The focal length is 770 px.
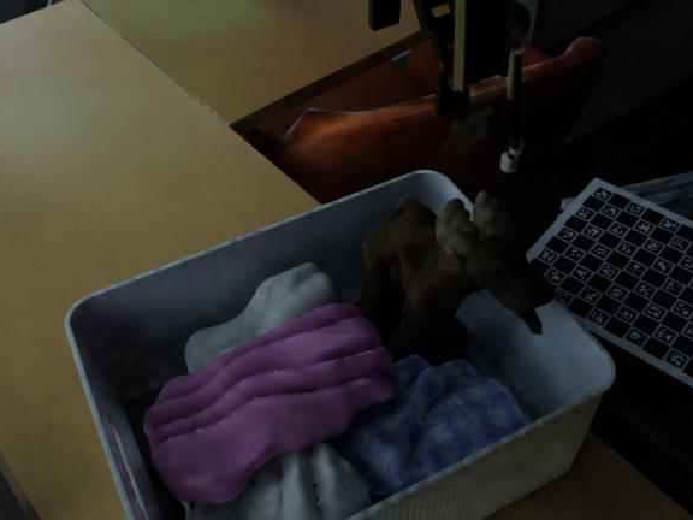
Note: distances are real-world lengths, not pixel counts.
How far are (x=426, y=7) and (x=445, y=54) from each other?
0.03m

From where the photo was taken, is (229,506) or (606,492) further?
(606,492)

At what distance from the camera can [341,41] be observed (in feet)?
4.01

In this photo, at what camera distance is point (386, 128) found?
1028 mm

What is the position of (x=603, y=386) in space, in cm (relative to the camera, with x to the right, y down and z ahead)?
(19.9, 9.8, 59.3)

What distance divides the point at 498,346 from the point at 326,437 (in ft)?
0.80

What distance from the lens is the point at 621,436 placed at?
0.92 m

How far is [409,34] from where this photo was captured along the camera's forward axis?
1.23 m

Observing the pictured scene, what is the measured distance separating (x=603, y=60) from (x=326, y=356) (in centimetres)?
75.7

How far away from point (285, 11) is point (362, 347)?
822mm

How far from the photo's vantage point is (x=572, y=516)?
27.09 inches

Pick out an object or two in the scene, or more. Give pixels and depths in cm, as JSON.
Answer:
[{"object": "brown plush animal", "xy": [438, 287], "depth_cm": 67.8}, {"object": "pink cloth", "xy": [220, 429], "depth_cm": 61.0}]

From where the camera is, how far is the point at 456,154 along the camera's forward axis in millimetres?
1164

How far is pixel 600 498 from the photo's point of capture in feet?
2.29

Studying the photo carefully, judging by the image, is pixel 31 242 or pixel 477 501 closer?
pixel 477 501

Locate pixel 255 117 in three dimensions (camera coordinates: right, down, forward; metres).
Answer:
(-0.131, -0.206, 1.112)

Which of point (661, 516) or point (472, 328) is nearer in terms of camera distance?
point (661, 516)

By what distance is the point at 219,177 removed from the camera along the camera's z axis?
101.2cm
